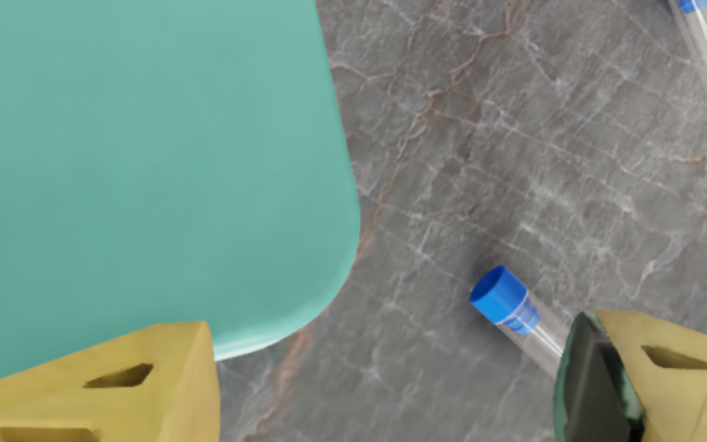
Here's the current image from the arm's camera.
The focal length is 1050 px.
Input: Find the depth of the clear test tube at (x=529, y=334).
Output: about 0.316 m
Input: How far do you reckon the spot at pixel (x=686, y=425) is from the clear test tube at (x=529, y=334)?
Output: about 0.238 m
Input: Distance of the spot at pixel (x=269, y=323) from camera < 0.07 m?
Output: no
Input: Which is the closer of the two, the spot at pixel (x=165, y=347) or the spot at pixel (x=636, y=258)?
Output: the spot at pixel (x=165, y=347)
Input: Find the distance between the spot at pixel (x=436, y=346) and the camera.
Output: about 0.323 m
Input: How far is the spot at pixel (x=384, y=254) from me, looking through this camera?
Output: about 0.320 m
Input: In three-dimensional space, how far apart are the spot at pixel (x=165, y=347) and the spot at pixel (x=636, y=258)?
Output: about 0.268 m
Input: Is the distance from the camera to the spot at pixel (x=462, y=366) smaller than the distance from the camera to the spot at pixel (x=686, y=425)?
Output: no
